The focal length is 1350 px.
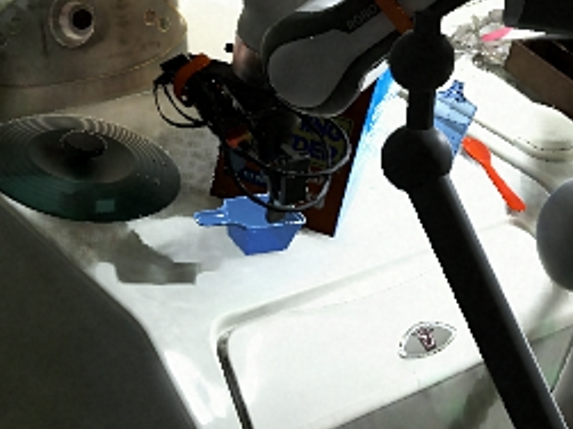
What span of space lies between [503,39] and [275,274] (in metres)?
0.858

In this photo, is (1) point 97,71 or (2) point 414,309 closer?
(2) point 414,309

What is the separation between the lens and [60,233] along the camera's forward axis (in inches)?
57.69

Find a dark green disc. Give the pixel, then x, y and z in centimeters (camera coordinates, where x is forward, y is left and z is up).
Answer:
(53, 149), at (159.7, 27.7, 7.8)

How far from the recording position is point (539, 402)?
0.702 metres

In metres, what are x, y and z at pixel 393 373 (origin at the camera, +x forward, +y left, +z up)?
(1.511, -0.116, -0.173)

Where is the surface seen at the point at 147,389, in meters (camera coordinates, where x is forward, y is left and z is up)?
(1.380, 0.142, -0.179)

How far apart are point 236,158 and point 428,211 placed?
2.652ft

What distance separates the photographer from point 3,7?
5.346 feet

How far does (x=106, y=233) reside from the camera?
148.9cm

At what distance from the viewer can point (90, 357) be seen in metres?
1.442

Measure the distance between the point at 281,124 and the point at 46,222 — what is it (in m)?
0.292

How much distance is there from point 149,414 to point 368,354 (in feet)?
0.856

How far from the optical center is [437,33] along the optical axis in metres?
0.697

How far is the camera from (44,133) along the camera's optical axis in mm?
1616

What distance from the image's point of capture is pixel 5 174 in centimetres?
152.9
